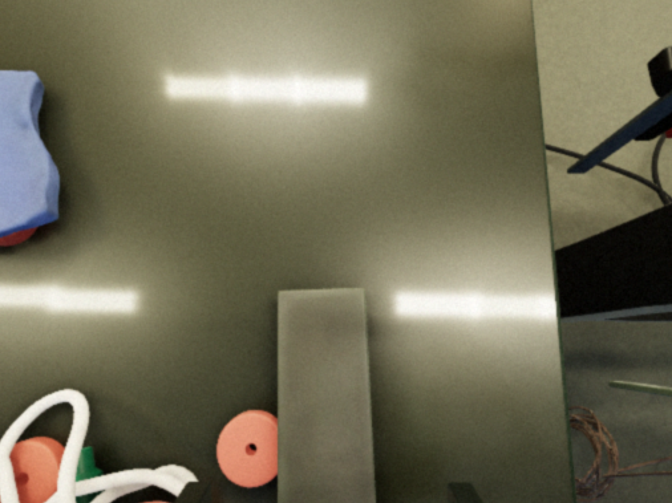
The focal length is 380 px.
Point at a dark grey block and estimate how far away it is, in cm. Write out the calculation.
Location: (315, 348)
Endpoints: (277, 418), (371, 418)
Size in the image = 371 - 277 = 94 px
True size ≈ 4.7 cm
Depth = focal length * true size / size in the image = 380 * 4.7 / 94 = 19.0 cm
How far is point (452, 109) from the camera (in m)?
0.254
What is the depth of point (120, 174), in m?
0.243
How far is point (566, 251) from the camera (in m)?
0.593
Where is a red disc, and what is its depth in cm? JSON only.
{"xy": [255, 429], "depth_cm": 20.1}
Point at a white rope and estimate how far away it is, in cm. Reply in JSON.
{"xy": [1, 462], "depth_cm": 18.7}
